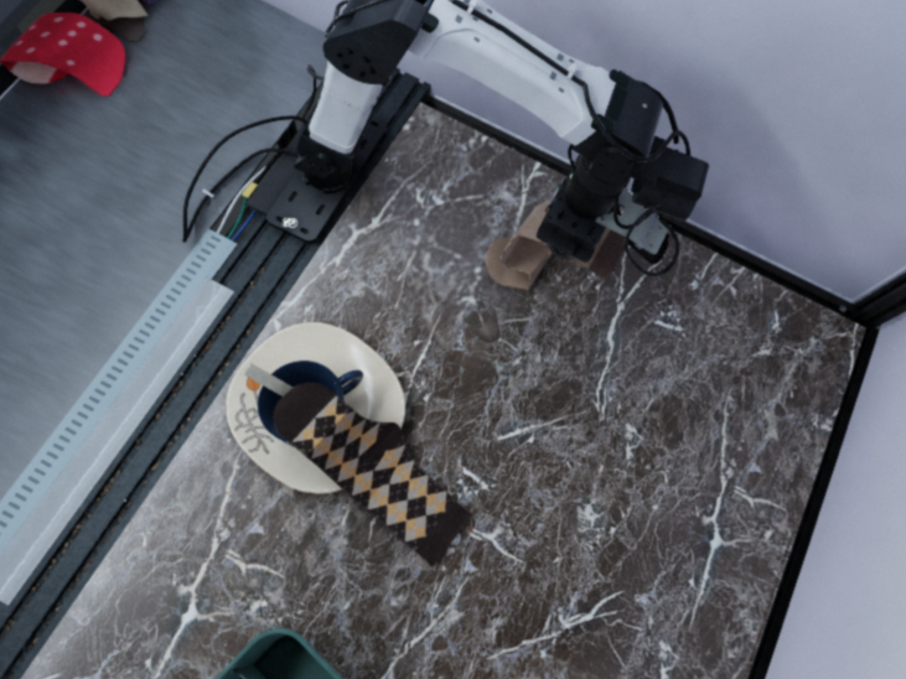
**Question:** Judging by the image, how wide do you think the red polka-dot cloth @ (94, 61) is?
**Answer:** 3.6in

